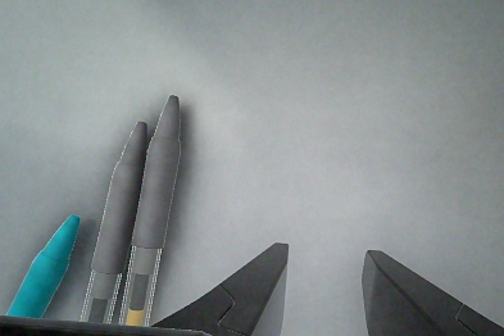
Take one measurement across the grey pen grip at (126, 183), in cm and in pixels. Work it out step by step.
Real size ≈ 5.8 cm
Opposite edges: (106, 274), (140, 122)
Size in the image = √((140 - 106)² + (274 - 122)²) = 156 px
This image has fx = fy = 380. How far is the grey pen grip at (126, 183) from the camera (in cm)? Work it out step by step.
Depth = focal length × real size / size in the image = 380 × 5.8 / 156 = 14.1 cm
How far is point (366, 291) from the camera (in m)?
0.101
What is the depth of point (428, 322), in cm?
6.5
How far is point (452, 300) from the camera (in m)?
0.074
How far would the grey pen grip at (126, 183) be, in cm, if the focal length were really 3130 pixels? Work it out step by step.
Depth = focal length × real size / size in the image = 3130 × 5.8 / 156 = 116.4 cm
